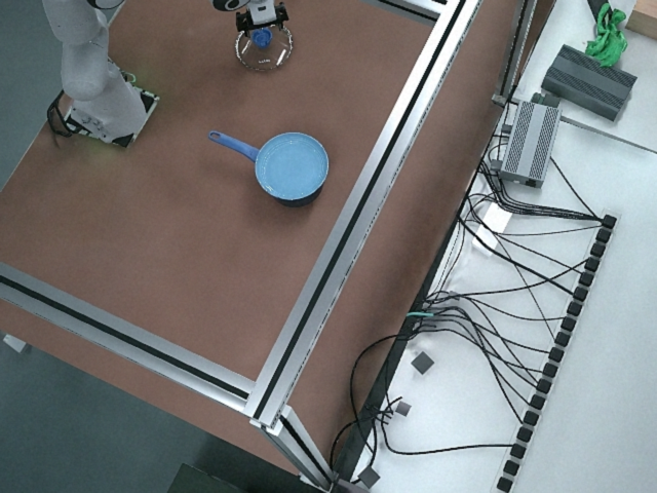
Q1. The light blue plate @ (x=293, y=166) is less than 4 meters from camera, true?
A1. yes

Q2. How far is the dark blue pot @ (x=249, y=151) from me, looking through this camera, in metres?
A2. roughly 2.34 meters

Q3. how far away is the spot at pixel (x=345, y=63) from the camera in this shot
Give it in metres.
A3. roughly 2.52 meters

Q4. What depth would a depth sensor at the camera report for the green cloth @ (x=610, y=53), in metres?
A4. roughly 2.40 meters

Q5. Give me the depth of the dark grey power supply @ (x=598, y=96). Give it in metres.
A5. roughly 2.37 meters

